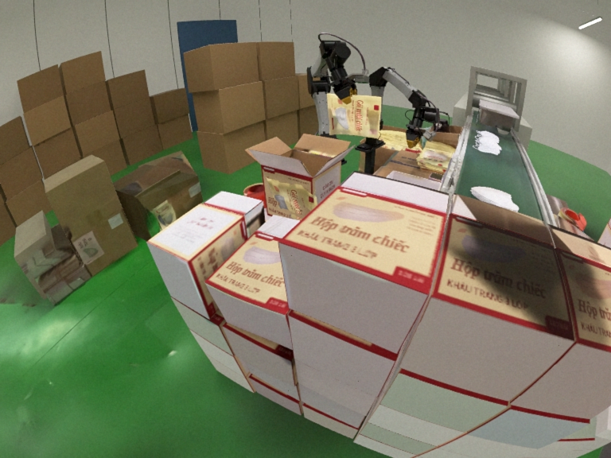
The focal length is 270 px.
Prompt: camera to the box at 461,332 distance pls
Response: 275 mm

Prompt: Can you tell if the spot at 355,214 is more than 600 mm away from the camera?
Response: no

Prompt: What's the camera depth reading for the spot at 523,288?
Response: 264 mm

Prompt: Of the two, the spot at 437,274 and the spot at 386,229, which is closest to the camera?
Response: the spot at 437,274

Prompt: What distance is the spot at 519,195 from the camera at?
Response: 670 mm

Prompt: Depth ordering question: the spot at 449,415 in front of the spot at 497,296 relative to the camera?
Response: no

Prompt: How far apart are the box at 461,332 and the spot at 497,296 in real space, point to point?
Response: 64 mm

